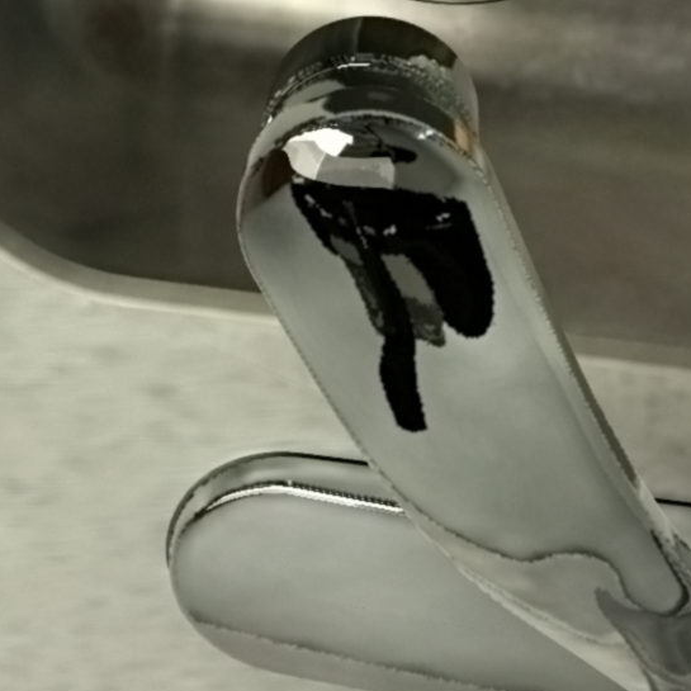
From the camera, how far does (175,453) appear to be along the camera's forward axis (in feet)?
1.14

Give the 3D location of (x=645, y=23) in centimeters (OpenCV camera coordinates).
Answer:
(8.7, -9.4, 44.1)

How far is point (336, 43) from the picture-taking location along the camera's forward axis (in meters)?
0.15

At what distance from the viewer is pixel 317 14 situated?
17.43 inches

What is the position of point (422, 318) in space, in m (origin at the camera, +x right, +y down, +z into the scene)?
(0.008, -0.003, 0.150)

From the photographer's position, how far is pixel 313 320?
152 mm

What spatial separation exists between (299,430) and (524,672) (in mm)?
76

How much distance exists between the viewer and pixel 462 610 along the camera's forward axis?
1.136ft

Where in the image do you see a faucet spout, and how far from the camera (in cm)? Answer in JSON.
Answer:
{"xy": [383, 236], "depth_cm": 14.4}

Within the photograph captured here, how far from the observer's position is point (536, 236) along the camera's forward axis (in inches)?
15.31

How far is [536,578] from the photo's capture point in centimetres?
18.9

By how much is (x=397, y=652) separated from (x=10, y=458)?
97 mm

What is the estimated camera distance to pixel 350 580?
347 mm
